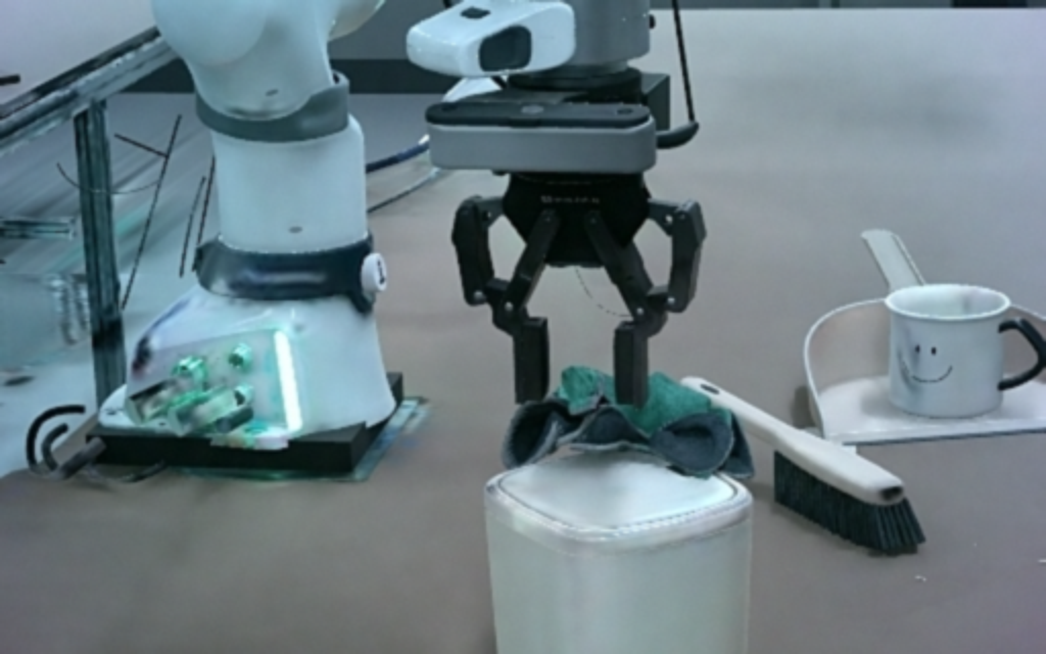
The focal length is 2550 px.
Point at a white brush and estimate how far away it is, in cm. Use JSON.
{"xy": [865, 497], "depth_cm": 169.7}
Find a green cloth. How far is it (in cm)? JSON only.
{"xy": [667, 428], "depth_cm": 149.8}
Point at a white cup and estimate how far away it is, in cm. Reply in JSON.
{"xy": [932, 352], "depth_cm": 193.9}
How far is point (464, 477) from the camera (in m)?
1.868
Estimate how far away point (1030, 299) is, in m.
2.277
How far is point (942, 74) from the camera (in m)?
3.318
